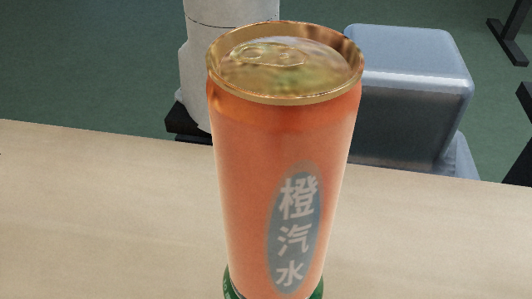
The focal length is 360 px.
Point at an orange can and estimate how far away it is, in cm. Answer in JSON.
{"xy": [280, 91], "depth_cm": 11.4}
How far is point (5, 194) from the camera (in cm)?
41.4
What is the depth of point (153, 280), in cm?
33.9
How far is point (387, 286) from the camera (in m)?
0.337
